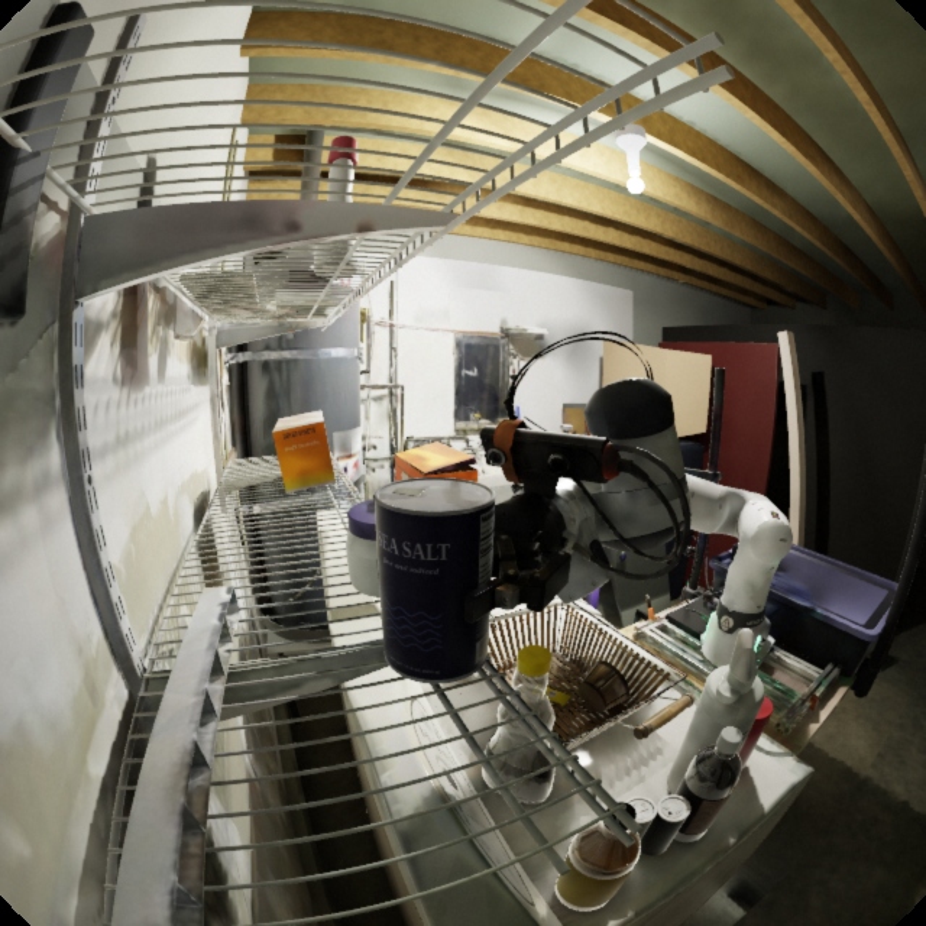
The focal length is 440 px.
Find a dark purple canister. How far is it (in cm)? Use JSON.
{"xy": [421, 537], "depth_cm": 26.8}
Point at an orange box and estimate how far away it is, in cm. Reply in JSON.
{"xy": [308, 463], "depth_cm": 80.9}
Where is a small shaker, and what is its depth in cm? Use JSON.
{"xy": [672, 805], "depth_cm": 35.1}
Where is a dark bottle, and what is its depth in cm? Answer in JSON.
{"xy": [714, 790], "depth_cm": 32.9}
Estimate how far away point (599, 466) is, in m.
0.364
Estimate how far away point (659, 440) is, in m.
0.405
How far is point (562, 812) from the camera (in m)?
0.437
